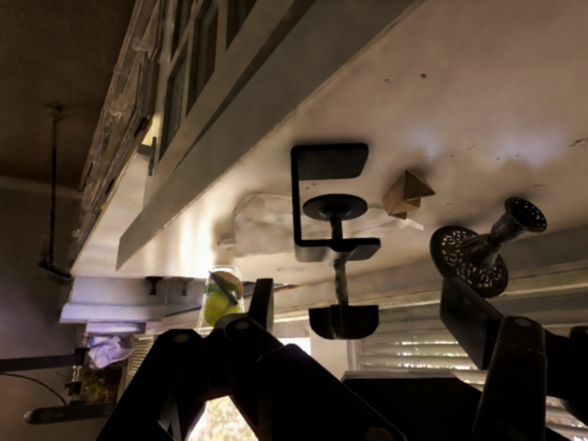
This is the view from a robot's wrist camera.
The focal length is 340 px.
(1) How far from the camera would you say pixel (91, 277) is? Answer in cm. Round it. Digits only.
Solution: 170
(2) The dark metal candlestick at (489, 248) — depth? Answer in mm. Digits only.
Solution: 354
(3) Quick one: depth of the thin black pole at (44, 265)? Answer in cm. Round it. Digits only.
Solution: 156
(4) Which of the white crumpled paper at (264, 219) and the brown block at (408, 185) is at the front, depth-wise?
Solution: brown block
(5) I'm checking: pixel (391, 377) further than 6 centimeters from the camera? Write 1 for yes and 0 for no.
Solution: 1
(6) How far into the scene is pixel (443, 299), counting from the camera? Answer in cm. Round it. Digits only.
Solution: 16
